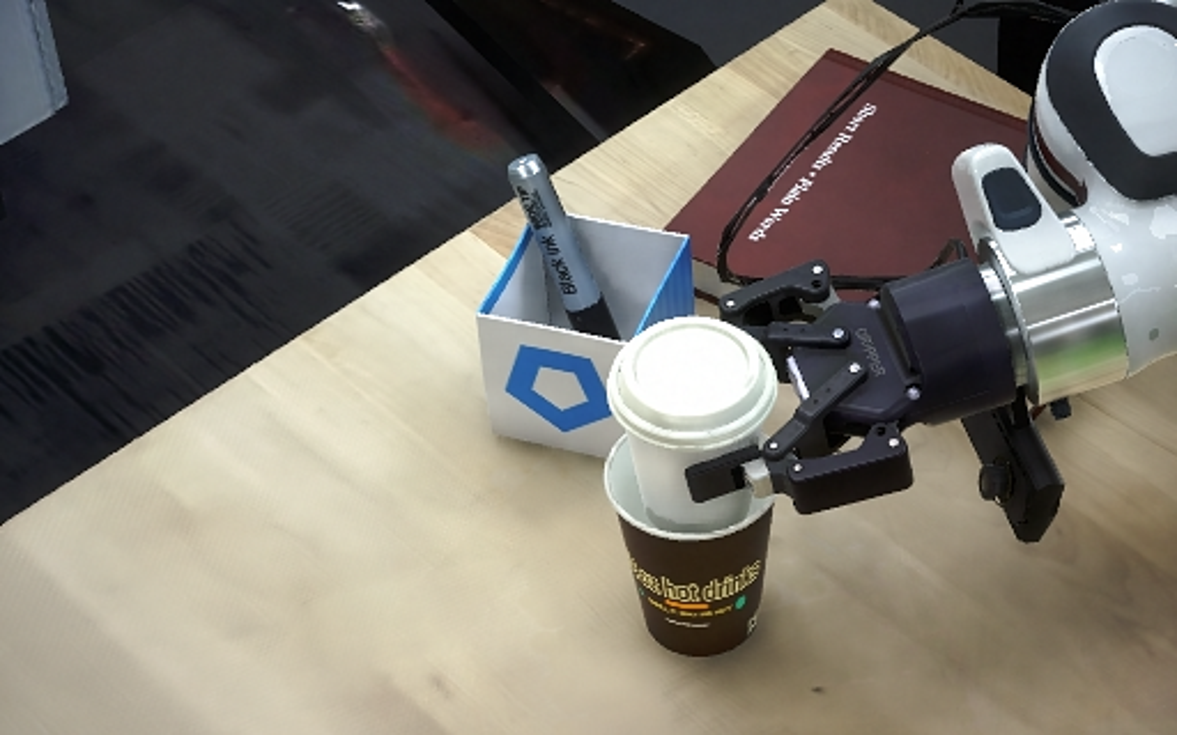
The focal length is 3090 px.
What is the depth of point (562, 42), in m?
3.123
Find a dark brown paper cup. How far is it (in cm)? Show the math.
Pixel: (699, 598)
Edges: (623, 540), (765, 560)
Apparent span = √((765 - 623)² + (560 - 540)²) = 143 px
Actual span ≈ 7.3 cm
Depth = focal length · actual span / apparent span = 3090 · 7.3 / 143 = 157.7 cm
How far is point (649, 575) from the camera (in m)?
1.558
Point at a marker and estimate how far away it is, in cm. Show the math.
Pixel: (559, 233)
Edges: (521, 158), (586, 307)
Apparent span = √((586 - 521)² + (307 - 158)²) = 163 px
Actual span ≈ 9.2 cm
Depth = focal length · actual span / apparent span = 3090 · 9.2 / 163 = 174.4 cm
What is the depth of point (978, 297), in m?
1.495
